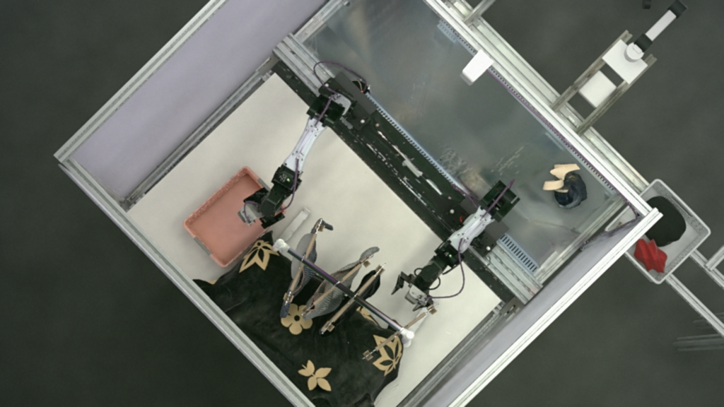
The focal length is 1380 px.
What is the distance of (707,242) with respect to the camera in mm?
5485

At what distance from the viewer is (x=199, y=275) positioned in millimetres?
4675

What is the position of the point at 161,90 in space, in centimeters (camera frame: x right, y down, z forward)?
(-58.5, -32.9, 402.5)

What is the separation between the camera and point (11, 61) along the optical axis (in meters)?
5.522

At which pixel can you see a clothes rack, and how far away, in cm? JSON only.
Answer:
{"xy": [287, 232], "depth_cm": 467.8}

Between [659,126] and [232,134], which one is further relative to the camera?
[659,126]

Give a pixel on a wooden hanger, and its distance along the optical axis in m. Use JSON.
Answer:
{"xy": [335, 318], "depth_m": 4.191}

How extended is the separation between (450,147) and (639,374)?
1.351m

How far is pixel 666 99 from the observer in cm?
555.1

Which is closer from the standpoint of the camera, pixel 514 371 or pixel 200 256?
pixel 200 256

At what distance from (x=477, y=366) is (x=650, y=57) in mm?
1310

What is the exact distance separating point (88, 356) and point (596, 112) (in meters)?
2.182

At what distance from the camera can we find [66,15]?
554.7cm

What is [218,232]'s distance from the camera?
4.689 metres

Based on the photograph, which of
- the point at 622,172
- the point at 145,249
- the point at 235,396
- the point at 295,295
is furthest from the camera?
the point at 235,396

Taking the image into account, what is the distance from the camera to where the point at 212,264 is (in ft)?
15.353

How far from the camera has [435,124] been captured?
15.582ft

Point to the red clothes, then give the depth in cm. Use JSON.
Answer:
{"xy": [657, 261], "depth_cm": 455.7}

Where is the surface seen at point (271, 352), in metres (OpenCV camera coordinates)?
(-0.294, 0.485, 4.497)

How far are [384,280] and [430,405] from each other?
1.636ft

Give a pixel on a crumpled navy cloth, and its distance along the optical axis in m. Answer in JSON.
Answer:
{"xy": [567, 198], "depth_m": 4.677}
